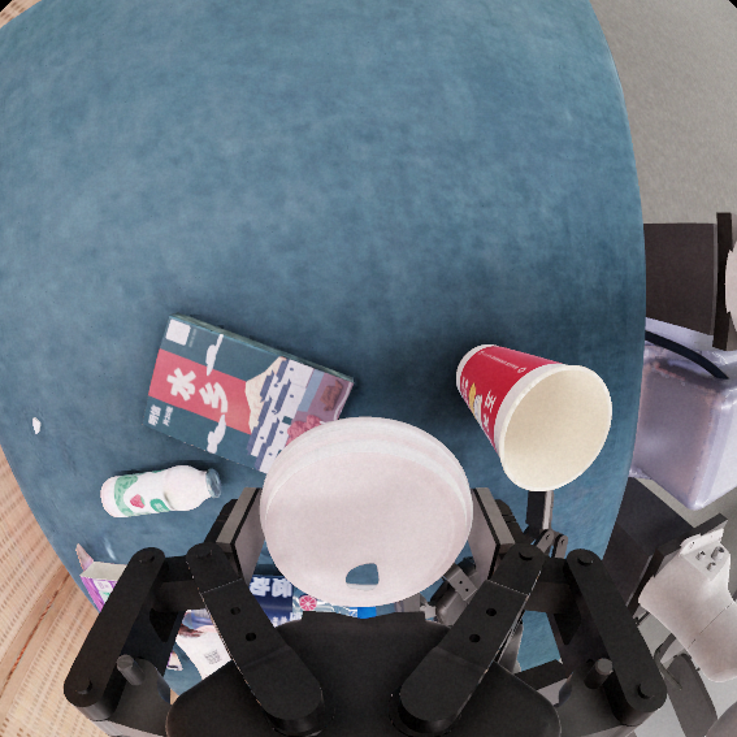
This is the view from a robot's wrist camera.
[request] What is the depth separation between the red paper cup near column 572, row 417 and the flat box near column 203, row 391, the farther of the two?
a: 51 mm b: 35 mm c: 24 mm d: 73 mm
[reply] b
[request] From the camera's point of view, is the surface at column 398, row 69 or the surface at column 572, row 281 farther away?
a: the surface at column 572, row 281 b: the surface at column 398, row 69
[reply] a
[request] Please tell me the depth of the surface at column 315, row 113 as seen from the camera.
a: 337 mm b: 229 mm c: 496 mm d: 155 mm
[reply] b
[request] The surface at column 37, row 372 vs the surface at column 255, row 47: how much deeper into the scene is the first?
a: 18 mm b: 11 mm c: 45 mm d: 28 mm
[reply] c
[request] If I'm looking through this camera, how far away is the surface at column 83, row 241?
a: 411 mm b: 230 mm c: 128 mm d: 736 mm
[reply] b
